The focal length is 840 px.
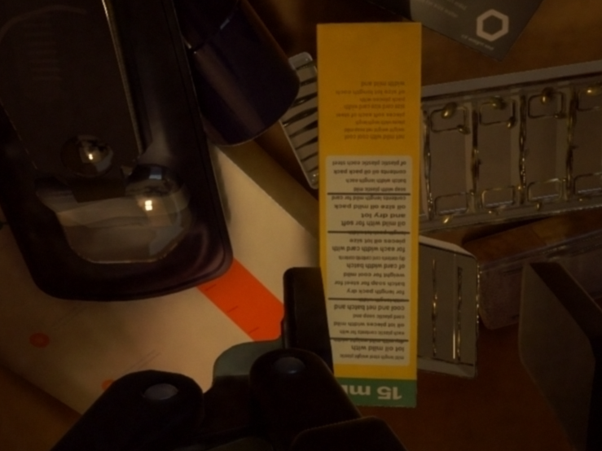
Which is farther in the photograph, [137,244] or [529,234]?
[529,234]

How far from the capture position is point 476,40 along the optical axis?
0.243 meters

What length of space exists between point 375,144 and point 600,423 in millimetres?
98

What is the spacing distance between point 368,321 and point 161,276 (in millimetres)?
68

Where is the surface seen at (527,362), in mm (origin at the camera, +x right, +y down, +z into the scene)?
(45, 27, 169)

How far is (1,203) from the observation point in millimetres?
233

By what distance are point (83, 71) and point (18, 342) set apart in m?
0.116

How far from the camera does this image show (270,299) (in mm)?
282

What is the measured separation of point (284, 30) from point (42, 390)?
0.502 ft

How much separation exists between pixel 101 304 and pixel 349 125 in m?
0.111

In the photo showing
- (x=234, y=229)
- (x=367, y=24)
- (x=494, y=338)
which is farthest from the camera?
(x=494, y=338)

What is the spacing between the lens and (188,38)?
0.220m

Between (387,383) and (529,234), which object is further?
(529,234)

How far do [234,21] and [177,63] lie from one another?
0.023 m

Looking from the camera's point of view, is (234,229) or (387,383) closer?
(387,383)

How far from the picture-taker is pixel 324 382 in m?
0.119

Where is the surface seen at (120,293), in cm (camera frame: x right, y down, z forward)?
(-5.6, 2.1, 25.8)

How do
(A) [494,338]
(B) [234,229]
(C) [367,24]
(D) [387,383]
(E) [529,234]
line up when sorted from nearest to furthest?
(C) [367,24] → (D) [387,383] → (B) [234,229] → (E) [529,234] → (A) [494,338]

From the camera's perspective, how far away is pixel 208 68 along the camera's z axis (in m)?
0.226

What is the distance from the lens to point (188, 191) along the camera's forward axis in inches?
9.28

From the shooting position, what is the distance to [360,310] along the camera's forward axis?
0.225 m

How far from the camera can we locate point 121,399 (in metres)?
0.115

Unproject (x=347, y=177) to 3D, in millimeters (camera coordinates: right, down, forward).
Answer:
(12, -13, 217)
